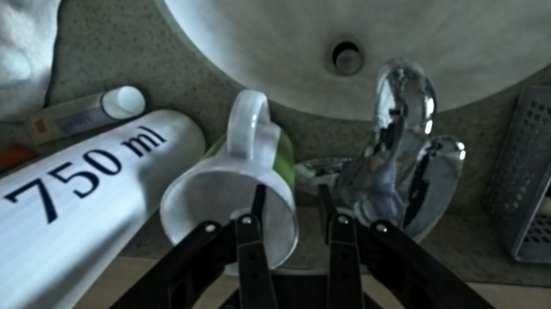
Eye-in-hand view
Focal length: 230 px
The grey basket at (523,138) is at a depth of 20.3 cm.
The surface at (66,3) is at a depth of 21.2 cm.
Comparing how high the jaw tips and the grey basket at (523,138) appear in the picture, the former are lower.
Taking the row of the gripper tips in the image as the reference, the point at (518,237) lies below it.
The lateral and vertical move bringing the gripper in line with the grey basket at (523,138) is 20.4 cm to the right and 3.1 cm up.
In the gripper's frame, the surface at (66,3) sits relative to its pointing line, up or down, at 14.7 cm up.
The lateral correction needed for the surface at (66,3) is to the left.
